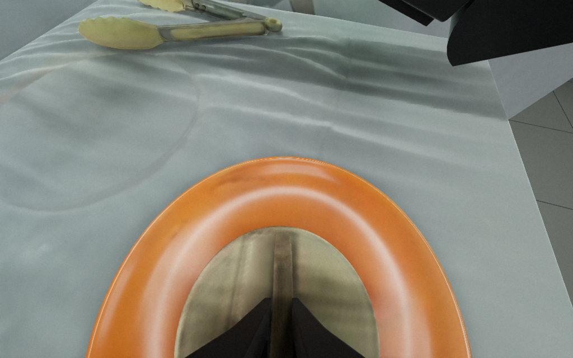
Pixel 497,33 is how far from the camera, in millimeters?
Approx. 125 mm
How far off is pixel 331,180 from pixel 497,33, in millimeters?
Approx. 156 mm
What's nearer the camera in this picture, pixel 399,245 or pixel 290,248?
Pixel 290,248
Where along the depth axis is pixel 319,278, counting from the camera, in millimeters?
Approx. 93 mm
